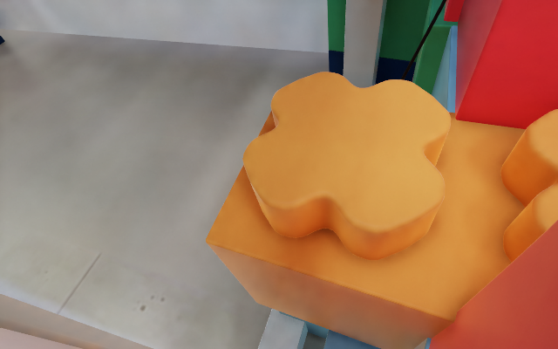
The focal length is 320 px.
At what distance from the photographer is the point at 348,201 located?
160 mm

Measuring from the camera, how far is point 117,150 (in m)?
0.726

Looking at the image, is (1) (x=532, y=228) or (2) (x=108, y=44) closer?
(1) (x=532, y=228)

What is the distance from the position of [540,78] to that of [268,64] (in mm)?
724

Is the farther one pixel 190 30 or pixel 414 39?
pixel 190 30

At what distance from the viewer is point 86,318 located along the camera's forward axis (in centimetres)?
49.8

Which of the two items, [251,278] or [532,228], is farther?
[251,278]

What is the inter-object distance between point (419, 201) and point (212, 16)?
886mm

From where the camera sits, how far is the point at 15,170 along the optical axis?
73.5cm

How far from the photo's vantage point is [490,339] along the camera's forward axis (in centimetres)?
10.4

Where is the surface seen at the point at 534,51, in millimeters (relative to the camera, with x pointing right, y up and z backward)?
(143, 68, -178)

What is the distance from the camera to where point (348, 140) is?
183 millimetres

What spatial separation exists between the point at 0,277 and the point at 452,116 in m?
0.741

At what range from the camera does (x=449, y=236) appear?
181 mm

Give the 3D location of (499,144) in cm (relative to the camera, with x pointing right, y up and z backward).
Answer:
(14.7, 2.0, -21.3)

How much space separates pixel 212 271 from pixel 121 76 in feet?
2.266

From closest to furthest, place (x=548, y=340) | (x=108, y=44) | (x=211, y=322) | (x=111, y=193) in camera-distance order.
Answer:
(x=548, y=340) → (x=211, y=322) → (x=111, y=193) → (x=108, y=44)

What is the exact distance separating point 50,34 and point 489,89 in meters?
1.445

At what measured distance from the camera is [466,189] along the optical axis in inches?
7.75

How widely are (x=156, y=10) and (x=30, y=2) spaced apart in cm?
53.2

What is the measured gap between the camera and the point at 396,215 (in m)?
0.152

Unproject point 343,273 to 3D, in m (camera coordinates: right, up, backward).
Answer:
(0.036, -0.055, -0.178)

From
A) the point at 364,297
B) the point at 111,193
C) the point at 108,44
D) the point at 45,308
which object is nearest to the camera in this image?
the point at 364,297
